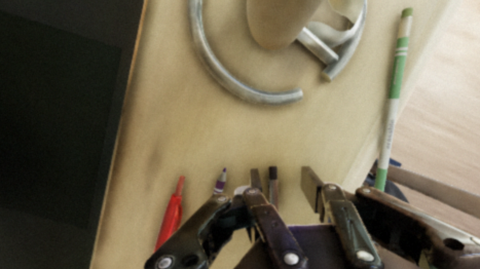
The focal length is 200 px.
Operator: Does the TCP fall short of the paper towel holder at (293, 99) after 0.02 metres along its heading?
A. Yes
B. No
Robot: B. No
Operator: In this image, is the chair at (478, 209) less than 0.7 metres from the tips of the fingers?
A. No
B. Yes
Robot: B. Yes
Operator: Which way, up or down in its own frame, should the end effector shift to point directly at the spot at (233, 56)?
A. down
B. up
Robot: B. up
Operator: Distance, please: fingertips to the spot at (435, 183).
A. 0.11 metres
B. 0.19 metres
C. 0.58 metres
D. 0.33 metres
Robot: D. 0.33 metres
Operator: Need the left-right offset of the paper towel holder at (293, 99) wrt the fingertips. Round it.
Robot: 0.01 metres to the right
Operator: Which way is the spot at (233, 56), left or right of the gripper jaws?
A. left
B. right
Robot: A. left
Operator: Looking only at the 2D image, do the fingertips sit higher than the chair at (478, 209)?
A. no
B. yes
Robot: B. yes
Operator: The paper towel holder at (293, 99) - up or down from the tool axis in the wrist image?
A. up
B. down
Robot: A. up
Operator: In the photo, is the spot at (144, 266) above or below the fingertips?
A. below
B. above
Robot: A. below
